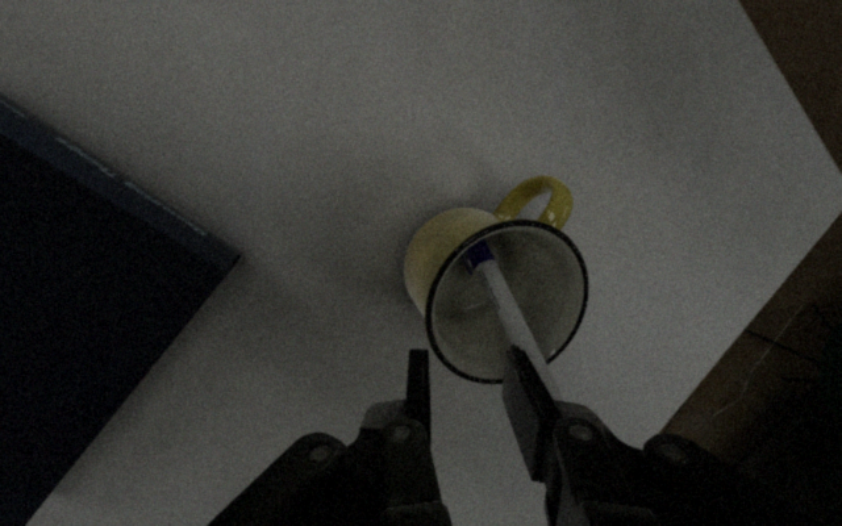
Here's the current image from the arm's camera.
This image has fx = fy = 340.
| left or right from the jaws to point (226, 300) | left |
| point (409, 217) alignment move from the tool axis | 2 centimetres left and 4 centimetres up |
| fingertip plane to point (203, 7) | 11 centimetres |
